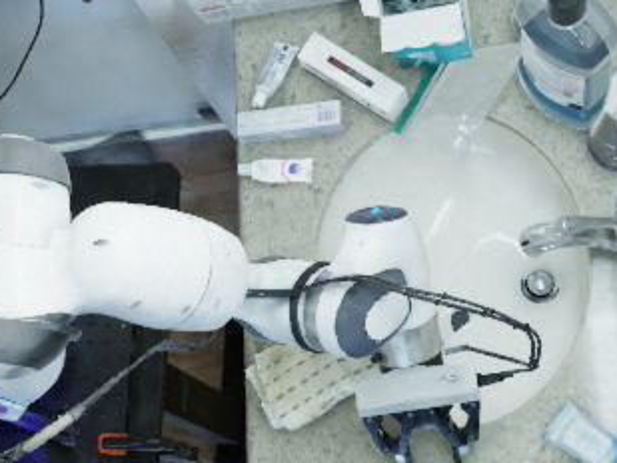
Give me the depth of the blue mouthwash bottle at pixel column 554, row 50.
=> 4.4 ft
How far back from the lens is the long box at pixel column 316, row 122?
=> 5.2 ft
Quick check: how far is the long box at pixel column 316, row 122 from the blue mouthwash bottle at pixel column 554, row 50?
=> 1.1 ft
Straight-line distance, pixel column 478, row 236 to pixel column 178, row 354?
=> 3.2 ft
Identify the one closer to the camera: pixel column 132, row 6 or pixel column 56, row 442.
=> pixel column 56, row 442
Estimate the distance from the camera to pixel column 212, row 426.
=> 6.8 ft
i need the depth for pixel column 146, row 442
=> 5.0 ft
which one is more distant pixel column 404, row 416 or pixel column 178, row 354
=> pixel column 178, row 354
